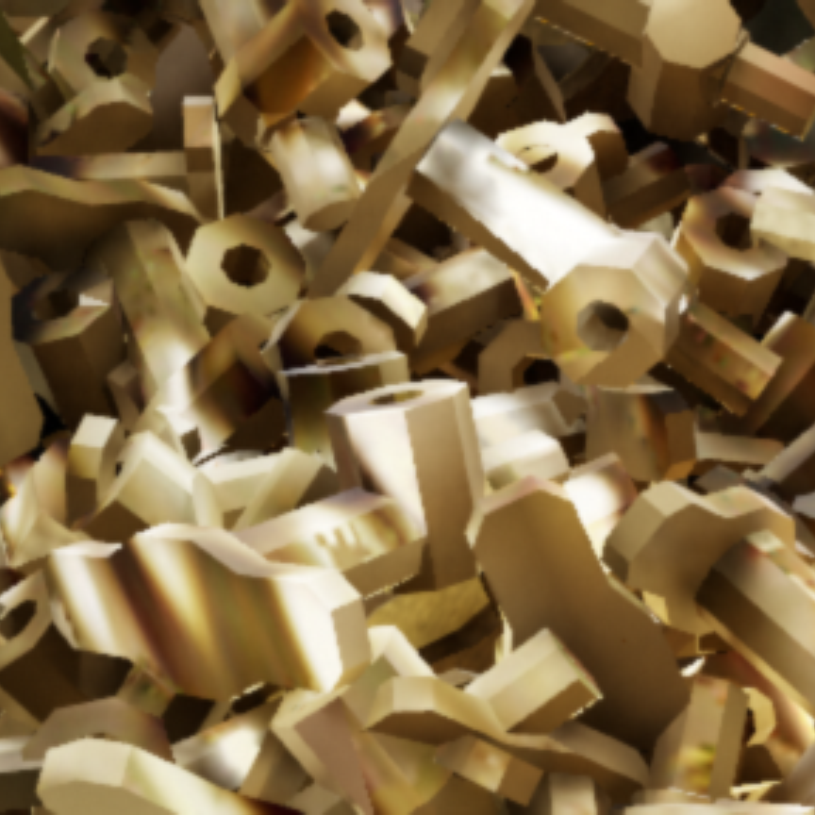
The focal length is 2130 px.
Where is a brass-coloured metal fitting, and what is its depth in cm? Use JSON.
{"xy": [646, 307], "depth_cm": 22.3}
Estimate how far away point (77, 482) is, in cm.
22.6
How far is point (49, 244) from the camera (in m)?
0.247
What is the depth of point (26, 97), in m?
0.276
